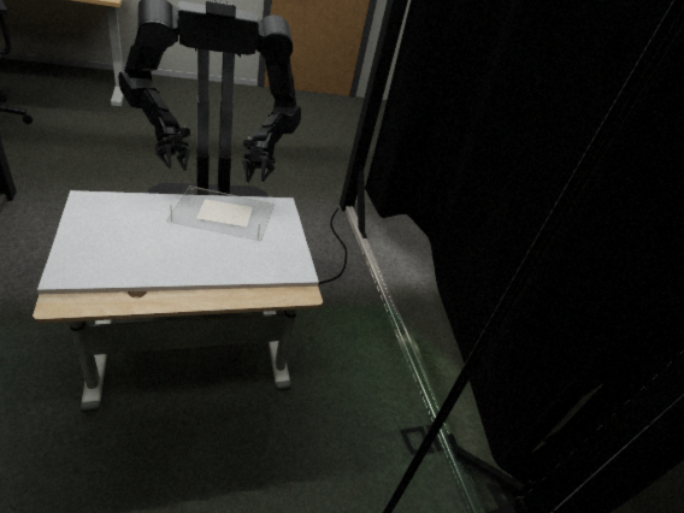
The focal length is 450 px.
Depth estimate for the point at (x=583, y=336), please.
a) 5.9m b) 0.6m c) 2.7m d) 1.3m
d

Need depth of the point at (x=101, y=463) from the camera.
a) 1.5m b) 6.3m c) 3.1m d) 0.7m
a

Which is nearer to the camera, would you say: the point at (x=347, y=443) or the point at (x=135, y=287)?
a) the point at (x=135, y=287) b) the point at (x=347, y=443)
a

